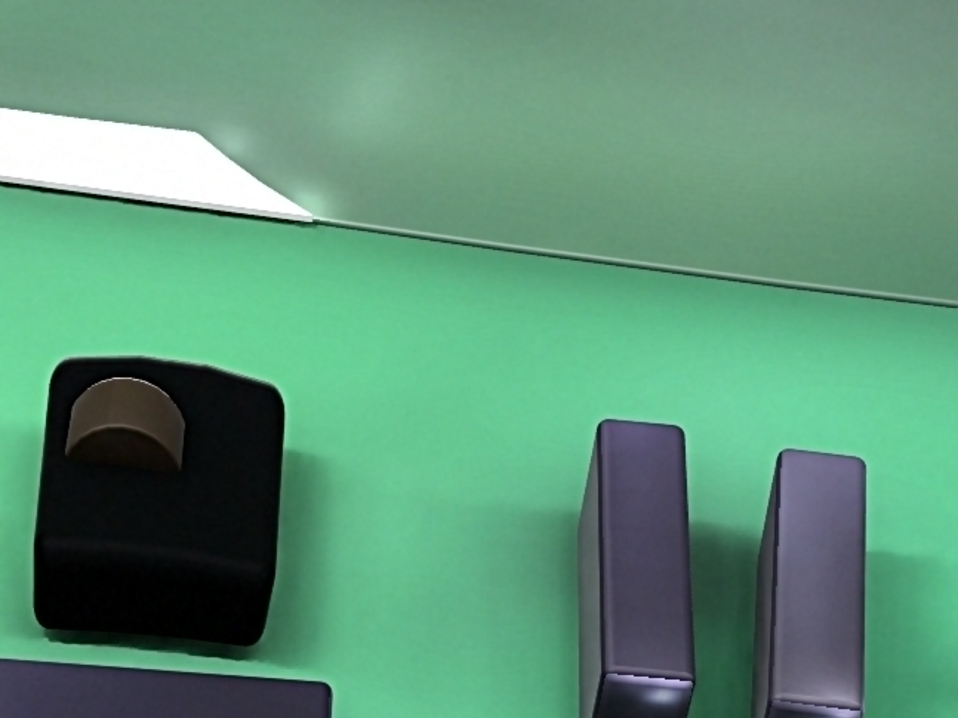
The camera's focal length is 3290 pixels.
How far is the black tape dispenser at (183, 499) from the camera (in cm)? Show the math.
Physical size ~ 9.2 cm
Edge pixels: (38, 487), (279, 508)
Size in the image = sqrt((279 - 38)**2 + (508 - 487)**2) = 242 px
Depth = focal length * physical size / size in the image = 3290 * 9.2 / 242 = 125.1 cm
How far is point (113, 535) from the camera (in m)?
1.226
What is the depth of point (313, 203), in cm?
144.4
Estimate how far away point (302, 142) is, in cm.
147.4
